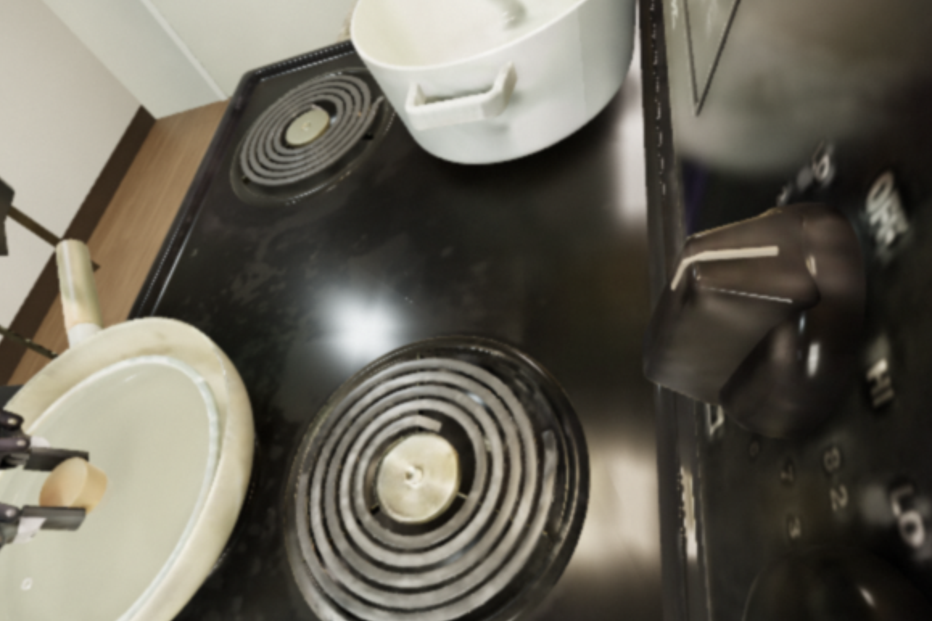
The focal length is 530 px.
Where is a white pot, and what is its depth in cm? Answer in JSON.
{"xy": [557, 36], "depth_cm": 37.3}
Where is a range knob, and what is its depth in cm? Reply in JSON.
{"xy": [741, 317], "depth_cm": 10.2}
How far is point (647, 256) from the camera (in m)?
0.394
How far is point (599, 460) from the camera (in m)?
0.337
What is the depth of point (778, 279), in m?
0.096
